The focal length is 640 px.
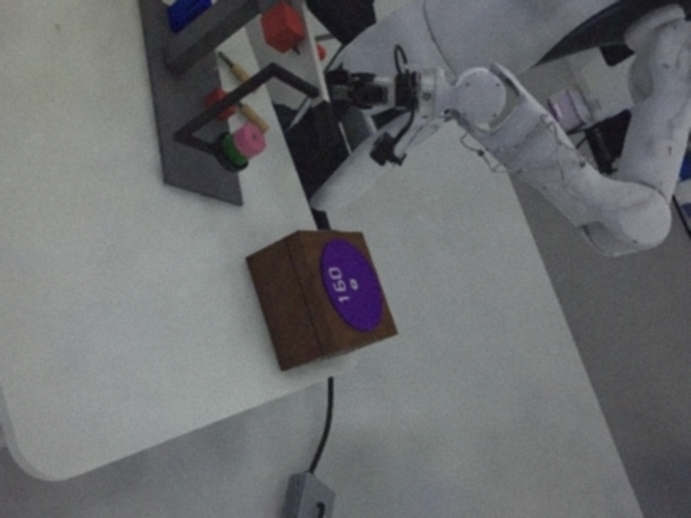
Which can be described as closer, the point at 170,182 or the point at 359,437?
the point at 170,182

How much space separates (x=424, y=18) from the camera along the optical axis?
1205 mm

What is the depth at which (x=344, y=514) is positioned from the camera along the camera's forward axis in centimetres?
196.4

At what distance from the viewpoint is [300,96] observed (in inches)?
108.27

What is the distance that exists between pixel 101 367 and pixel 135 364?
42 mm

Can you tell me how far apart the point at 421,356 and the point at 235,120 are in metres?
1.92

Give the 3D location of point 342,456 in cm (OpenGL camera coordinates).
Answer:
(-1.1, -63.7, -205.9)

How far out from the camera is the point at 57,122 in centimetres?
74.1

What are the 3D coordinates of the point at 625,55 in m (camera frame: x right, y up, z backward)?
(0.565, 0.410, -1.291)

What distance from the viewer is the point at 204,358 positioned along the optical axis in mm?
786

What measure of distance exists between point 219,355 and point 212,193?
23.5 centimetres

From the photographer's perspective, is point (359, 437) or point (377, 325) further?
point (359, 437)

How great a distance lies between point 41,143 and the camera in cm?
71.1

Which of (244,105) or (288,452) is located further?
(288,452)

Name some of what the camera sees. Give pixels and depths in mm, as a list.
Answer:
- rig (189, 51): 899 mm
- case (311, 324): 856 mm
- disc (351, 269): 930 mm
- green weight (236, 154): 838 mm

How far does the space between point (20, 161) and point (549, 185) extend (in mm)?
741

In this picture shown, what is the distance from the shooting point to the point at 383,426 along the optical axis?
7.618ft

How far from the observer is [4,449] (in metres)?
1.22
